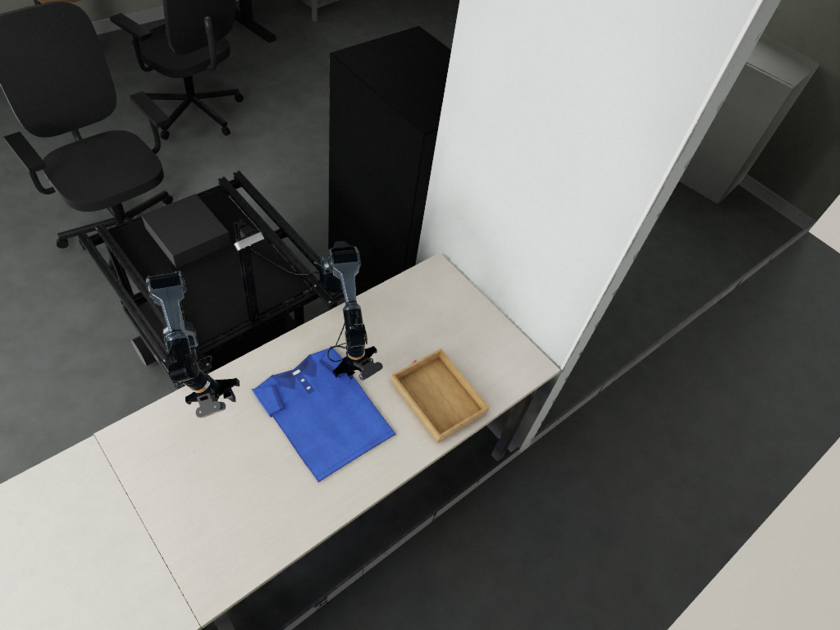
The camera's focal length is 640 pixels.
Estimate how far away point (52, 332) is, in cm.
304.3
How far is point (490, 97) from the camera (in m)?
2.006
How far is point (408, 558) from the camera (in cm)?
260.0
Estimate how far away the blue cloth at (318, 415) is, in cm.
214.8
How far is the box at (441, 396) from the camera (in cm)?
225.2
